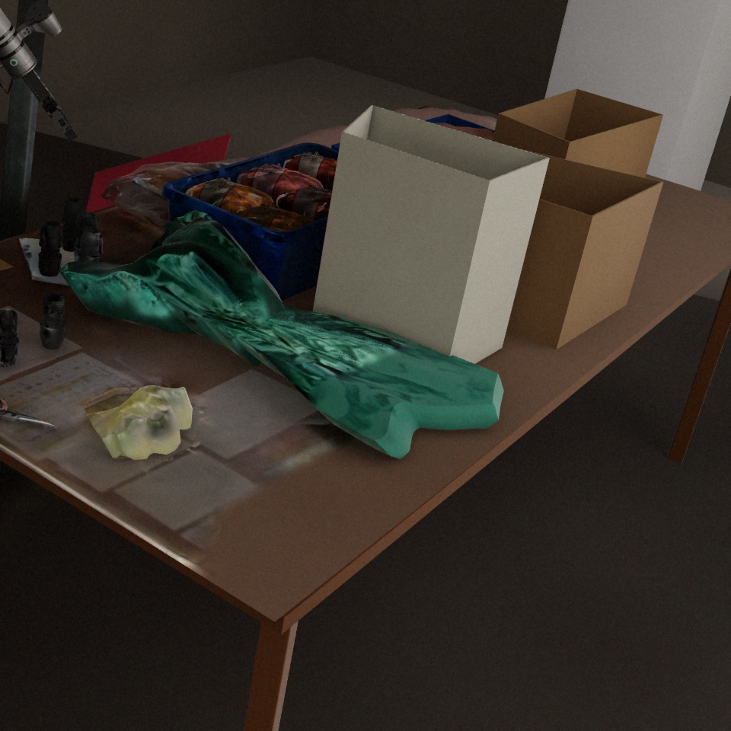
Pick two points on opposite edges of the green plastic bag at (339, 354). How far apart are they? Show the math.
True span ≈ 72.8 cm
Edges: (138, 258), (489, 426)
Span in the image = sqrt((489 - 138)^2 + (426 - 258)^2) = 389 px
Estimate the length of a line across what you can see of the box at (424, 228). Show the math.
True span ≈ 41.5 cm
Edges: (398, 334), (450, 128)
Span in the image = sqrt((450 - 398)^2 + (334 - 128)^2) = 212 px
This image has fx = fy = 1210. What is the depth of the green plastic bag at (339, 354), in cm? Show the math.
Depth = focal length * true span / span in the image = 1210 * 72.8 / 389 = 226.4 cm
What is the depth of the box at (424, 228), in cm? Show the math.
Depth = focal length * true span / span in the image = 1210 * 41.5 / 212 = 236.9 cm
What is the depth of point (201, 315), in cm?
224.7
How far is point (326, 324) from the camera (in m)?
2.281
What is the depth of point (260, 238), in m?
2.389
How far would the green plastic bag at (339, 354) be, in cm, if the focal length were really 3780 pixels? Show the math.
Depth = focal length * true span / span in the image = 3780 * 72.8 / 389 = 707.4 cm
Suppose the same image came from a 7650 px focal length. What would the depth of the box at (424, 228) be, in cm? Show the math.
Depth = focal length * true span / span in the image = 7650 * 41.5 / 212 = 1497.5 cm
